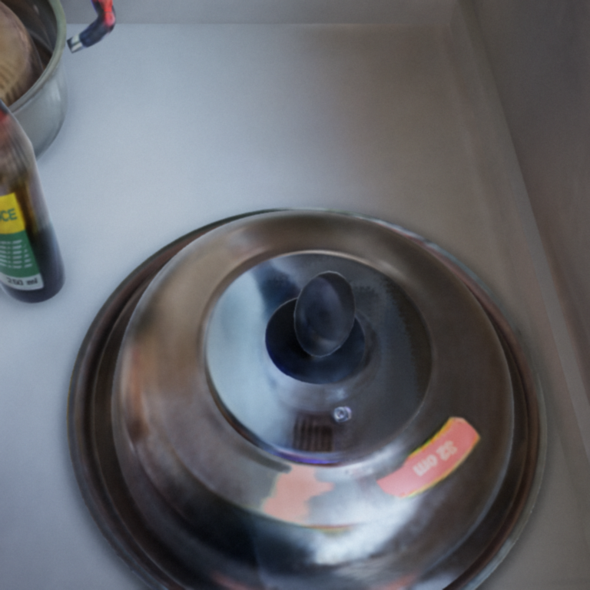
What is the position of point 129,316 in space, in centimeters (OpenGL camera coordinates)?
(-12.9, -1.6, -67.0)

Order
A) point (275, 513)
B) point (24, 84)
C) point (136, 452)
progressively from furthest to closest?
point (24, 84)
point (136, 452)
point (275, 513)

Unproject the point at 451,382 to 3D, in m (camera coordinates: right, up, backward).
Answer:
(0.105, -0.059, -0.581)

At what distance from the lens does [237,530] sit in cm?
53.2

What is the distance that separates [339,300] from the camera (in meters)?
0.54

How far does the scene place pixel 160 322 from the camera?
606mm

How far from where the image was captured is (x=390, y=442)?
55.2 cm

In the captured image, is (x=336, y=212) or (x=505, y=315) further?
(x=336, y=212)

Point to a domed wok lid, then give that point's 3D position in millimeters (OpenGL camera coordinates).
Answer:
(278, 395), at (-11, -65, -561)

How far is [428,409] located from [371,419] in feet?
0.13

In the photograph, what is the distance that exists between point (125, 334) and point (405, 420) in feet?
0.70

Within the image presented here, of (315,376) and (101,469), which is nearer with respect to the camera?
(315,376)

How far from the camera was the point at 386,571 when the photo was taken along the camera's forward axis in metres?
0.54

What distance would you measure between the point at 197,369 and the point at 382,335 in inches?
5.04

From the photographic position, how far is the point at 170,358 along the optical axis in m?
0.59

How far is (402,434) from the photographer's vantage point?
1.821 feet

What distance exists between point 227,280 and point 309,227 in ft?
0.26

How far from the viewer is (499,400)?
0.59m
